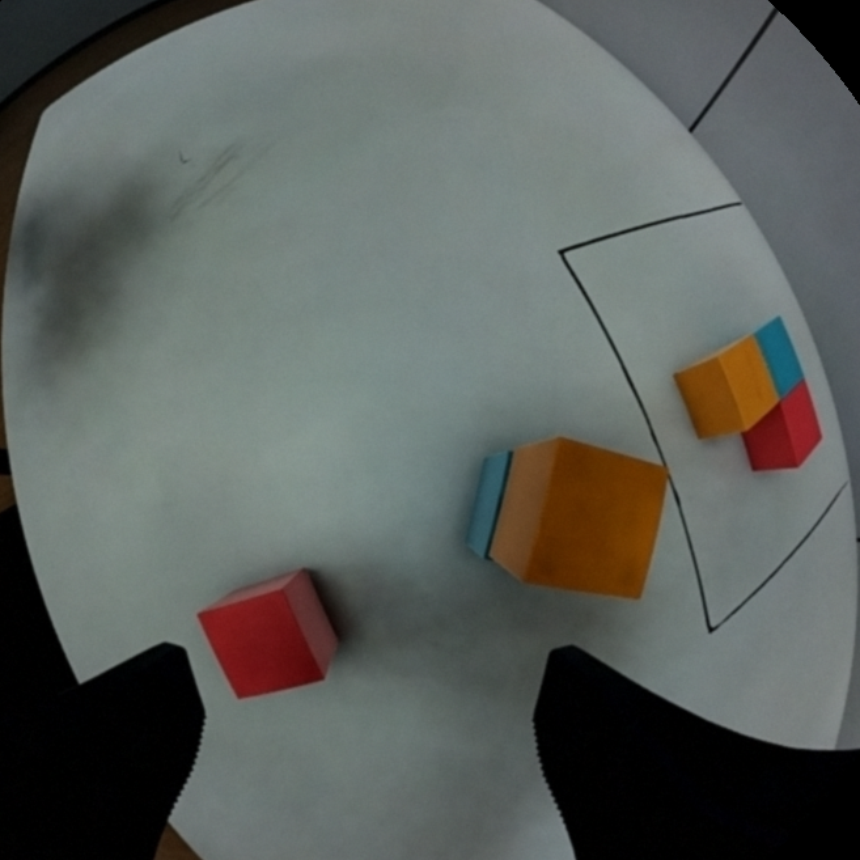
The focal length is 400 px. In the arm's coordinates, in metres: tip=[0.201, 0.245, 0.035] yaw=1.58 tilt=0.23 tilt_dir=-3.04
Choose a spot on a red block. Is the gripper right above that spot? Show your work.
Red block: at (254, 638)
Where the gripper would land: (381, 572)
Error right in the image: about -0.047 m
Error up in the image: about -0.020 m
Image right, in the arm's axes = (cos(yaw), sin(yaw)) = (cos(1.58), sin(1.58)) = (-0.009, 1.000)
Image up, in the arm's axes = (-sin(yaw), cos(yaw)) = (-1.000, -0.009)
Move = error right * image right + error up * image up = -0.047 * (-0.009, 1.000) + (-0.020) * (-1.000, -0.009) = (0.020, -0.047) m
New position = tip + move = (0.201, 0.245) + (0.020, -0.047) = (0.221, 0.198) m
Length of the move = sqrt(0.020^2 + (-0.047)^2) = 0.051 m
Lined up (within 0.02 m)? 0.051 >= 0.02, so no
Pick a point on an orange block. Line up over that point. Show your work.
Orange block: at (583, 522)
Where the gripper would land: (381, 572)
Error right in the image: about 0.056 m
Error up in the image: about 0.029 m
Image right, in the arm's axes = (cos(yaw), sin(yaw)) = (cos(1.58), sin(1.58)) = (-0.009, 1.000)
Image up, in the arm's axes = (-sin(yaw), cos(yaw)) = (-1.000, -0.009)
Move = error right * image right + error up * image up = 0.056 * (-0.009, 1.000) + 0.029 * (-1.000, -0.009) = (-0.030, 0.056) m
New position = tip + move = (0.201, 0.245) + (-0.030, 0.056) = (0.171, 0.301) m
Length of the move = sqrt((-0.030)^2 + 0.056^2) = 0.064 m
Lined up before moving (within 0.02 m)? 0.064 >= 0.02, so no
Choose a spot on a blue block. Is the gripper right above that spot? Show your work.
Blue block: at (484, 504)
Where the gripper would land: (381, 572)
Error right in the image: about 0.042 m
Error up in the image: about 0.032 m
Image right, in the arm's axes = (cos(yaw), sin(yaw)) = (cos(1.58), sin(1.58)) = (-0.009, 1.000)
Image up, in the arm's axes = (-sin(yaw), cos(yaw)) = (-1.000, -0.009)
Move = error right * image right + error up * image up = 0.042 * (-0.009, 1.000) + 0.032 * (-1.000, -0.009) = (-0.032, 0.042) m
New position = tip + move = (0.201, 0.245) + (-0.032, 0.042) = (0.169, 0.287) m
Length of the move = sqrt((-0.032)^2 + 0.042^2) = 0.053 m
Lined up (within 0.02 m)? 0.053 >= 0.02, so no
